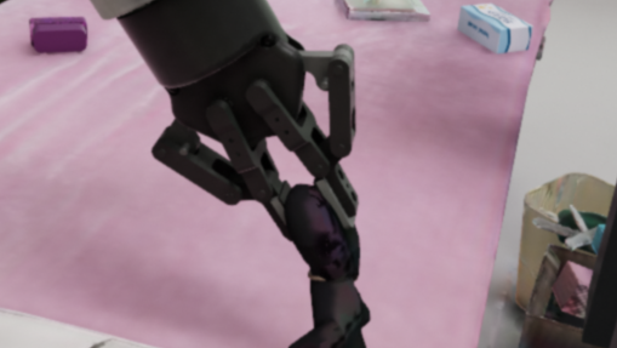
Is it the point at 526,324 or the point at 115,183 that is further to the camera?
the point at 526,324

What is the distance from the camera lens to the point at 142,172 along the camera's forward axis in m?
0.88

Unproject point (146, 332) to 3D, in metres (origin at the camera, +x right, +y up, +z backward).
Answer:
(-0.119, -0.116, -0.681)

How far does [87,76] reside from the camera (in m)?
1.06

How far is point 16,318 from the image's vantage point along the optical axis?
2.207ft

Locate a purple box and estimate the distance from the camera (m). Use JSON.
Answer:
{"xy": [64, 29], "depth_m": 1.103}

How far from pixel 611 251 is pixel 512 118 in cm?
26.2

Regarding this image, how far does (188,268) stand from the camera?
75.3 cm

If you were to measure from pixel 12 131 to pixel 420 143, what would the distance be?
42.1 cm

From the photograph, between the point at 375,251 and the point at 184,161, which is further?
the point at 375,251

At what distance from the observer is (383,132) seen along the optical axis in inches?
39.20

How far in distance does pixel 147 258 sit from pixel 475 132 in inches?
16.63

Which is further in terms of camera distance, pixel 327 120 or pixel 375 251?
pixel 327 120

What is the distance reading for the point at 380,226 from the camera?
0.83m

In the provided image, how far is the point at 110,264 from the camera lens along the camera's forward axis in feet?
2.46

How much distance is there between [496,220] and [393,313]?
0.18 meters

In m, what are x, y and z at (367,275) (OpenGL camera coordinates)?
(0.049, -0.085, -0.762)

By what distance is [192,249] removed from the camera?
77.8 centimetres
